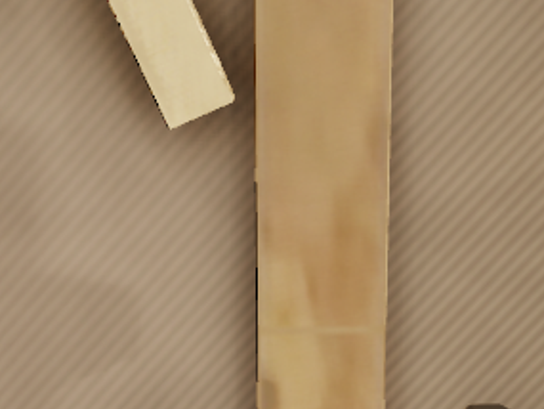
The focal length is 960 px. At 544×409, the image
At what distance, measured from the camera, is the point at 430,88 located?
0.443 ft

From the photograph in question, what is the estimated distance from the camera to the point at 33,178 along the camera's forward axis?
0.454 feet

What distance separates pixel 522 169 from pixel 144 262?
0.186 feet

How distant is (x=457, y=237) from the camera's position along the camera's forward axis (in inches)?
5.56

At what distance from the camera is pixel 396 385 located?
147 mm

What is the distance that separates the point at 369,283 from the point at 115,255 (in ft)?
0.122

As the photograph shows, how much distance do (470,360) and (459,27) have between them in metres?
0.050

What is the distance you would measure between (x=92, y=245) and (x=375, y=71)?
4.8 centimetres

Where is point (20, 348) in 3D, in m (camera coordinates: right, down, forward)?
(-0.038, 0.021, 0.145)

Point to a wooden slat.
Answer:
(329, 356)

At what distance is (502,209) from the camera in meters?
0.140

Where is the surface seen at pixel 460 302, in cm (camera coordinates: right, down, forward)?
(2.8, 1.5, 14.4)

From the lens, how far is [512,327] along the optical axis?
0.145m

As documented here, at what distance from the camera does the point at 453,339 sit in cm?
14.6

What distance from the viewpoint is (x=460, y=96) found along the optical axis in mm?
135
